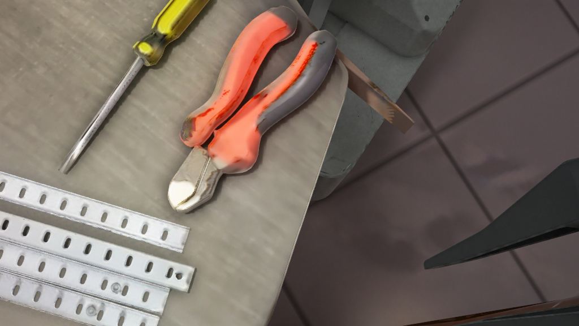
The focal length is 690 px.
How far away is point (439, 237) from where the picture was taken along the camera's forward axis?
4.708 feet

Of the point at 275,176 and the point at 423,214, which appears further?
the point at 423,214

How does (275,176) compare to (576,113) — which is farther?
(576,113)

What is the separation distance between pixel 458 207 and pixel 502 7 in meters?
0.501

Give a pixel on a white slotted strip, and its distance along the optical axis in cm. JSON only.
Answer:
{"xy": [13, 189], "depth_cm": 42.2}

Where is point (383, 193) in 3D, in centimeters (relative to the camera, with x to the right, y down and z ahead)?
(19.8, 6.5, 144.5)

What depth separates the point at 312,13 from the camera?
1.055 meters

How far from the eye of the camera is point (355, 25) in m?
1.253

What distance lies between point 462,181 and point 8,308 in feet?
3.933

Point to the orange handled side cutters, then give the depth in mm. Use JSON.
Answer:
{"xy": [318, 50], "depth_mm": 454}

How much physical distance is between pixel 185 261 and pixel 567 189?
10.11 inches

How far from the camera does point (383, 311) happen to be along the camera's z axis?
1.379 meters

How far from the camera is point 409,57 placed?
125.3 centimetres

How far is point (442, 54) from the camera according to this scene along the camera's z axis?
155.1 cm

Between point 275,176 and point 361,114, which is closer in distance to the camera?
point 275,176

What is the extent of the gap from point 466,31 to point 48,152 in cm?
130.5

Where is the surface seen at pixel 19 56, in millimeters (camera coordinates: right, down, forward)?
(-176, -69, 447)

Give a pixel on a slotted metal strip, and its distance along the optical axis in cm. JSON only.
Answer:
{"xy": [36, 258], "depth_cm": 41.3}

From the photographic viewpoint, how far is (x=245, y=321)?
1.381 feet

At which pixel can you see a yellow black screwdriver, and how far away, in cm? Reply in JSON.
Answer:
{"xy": [173, 16], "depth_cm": 44.8}

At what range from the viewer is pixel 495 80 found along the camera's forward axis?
155.1 cm
